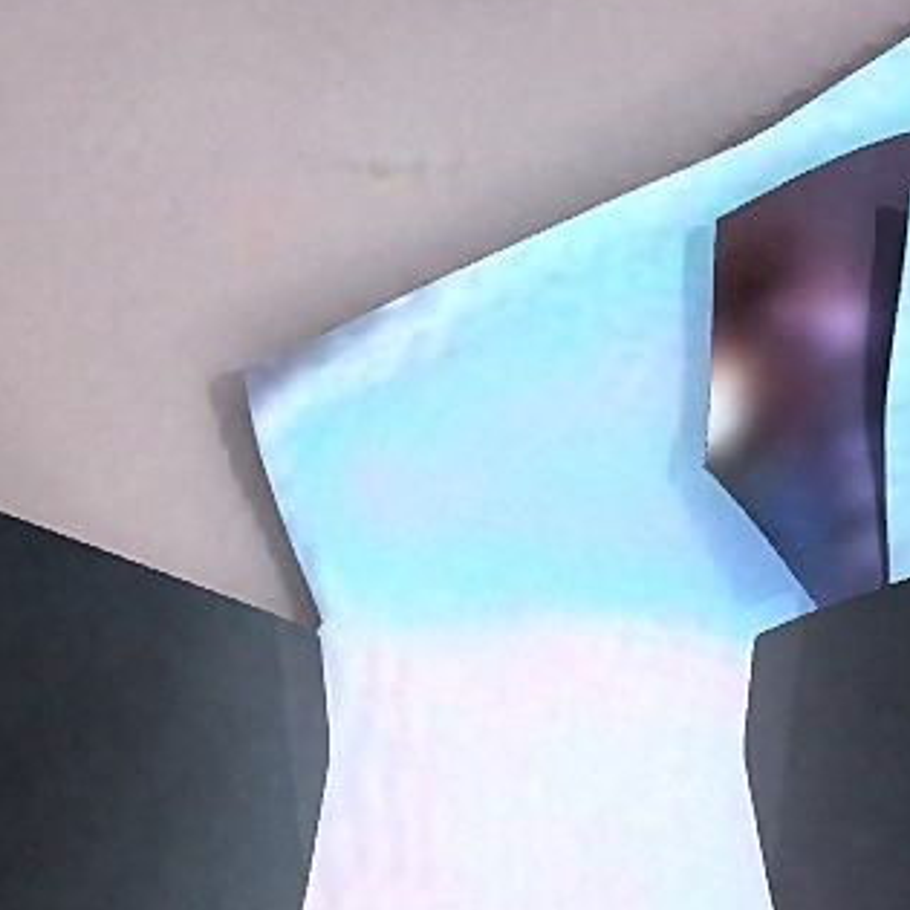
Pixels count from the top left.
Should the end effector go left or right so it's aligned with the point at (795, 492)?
Right.

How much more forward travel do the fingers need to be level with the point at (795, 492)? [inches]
Roughly 3 inches.

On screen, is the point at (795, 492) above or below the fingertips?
The point at (795, 492) appears above the fingertips in the camera image.

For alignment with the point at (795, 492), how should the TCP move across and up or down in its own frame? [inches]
1 inch right; 1 inch down.

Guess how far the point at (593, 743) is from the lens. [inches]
Roughly 7 inches.

